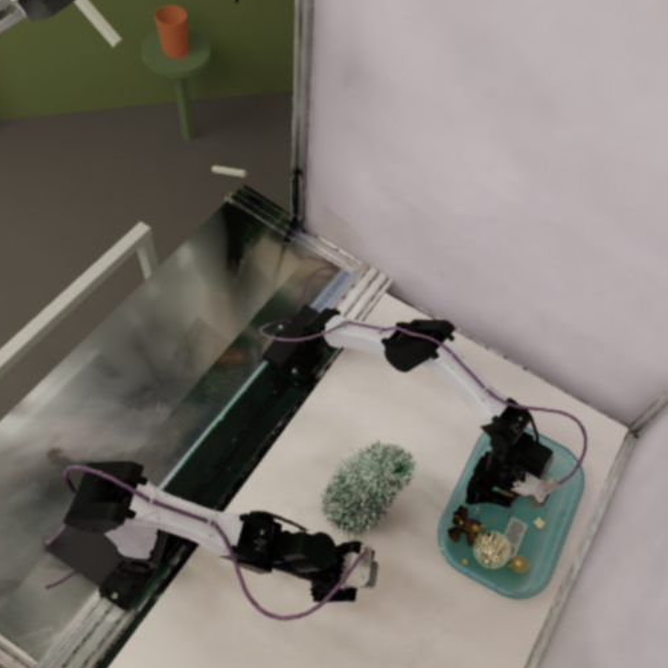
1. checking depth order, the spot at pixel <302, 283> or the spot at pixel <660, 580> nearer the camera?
The spot at pixel <660, 580>.
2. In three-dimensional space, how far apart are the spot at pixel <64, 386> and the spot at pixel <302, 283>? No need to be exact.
0.6 m.
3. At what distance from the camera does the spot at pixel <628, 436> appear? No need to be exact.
1.6 m.
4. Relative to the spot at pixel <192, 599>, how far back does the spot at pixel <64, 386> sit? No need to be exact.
0.2 m.
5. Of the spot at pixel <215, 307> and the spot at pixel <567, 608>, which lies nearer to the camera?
The spot at pixel <567, 608>.
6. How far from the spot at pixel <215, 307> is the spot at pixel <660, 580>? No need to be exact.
1.2 m.
